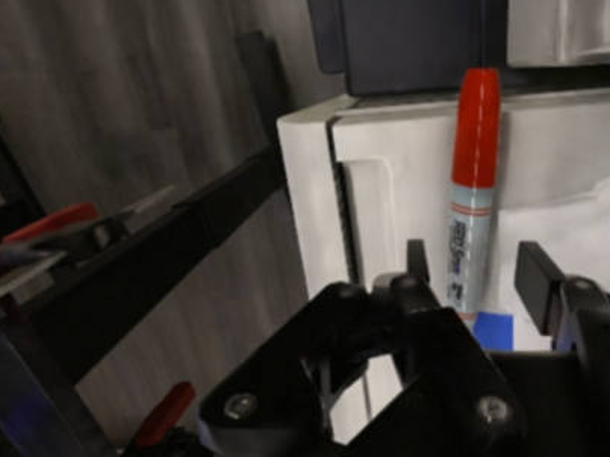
[INFO] the marker at (468, 209) range from camera: 7.1 in.
[INFO] distance camera to the spot at pixel (59, 132): 53.9 in.
[INFO] the spot at pixel (192, 17) z distance from camera: 46.1 in.
[INFO] distance between the spot at pixel (182, 91) and the marker at (468, 209): 46.9 in.
[INFO] true distance the spot at pixel (192, 17) to the spot at pixel (483, 49): 41.2 in.
